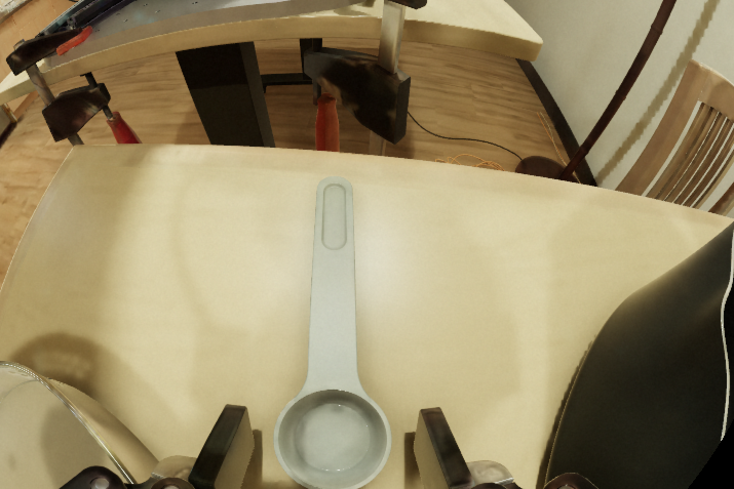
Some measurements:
<question>In the direction the gripper is pointing, how far off is the measuring spoon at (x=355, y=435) in centimeters? Just the number.</question>
<answer>0.7</answer>
<question>In this wrist-cam shot, is the surface at (x=224, y=175) right of the fingers? Return a boolean.</question>
<answer>False</answer>
<question>Sideways, where's the measuring spoon compared to the fingertips in centimeters? Just the number. Count right as positive.</question>
<answer>+0.9</answer>
<question>Is the surface at (x=484, y=200) rightward of where the gripper currently is? Return a boolean.</question>
<answer>True</answer>
<question>gripper to the surface at (x=194, y=43): go left or go right?</question>
<answer>left</answer>
<question>find the forward offset of the surface at (x=194, y=43) from the fingertips along the approach axis
Answer in centimeters. Just the number.</question>
<answer>12.7</answer>
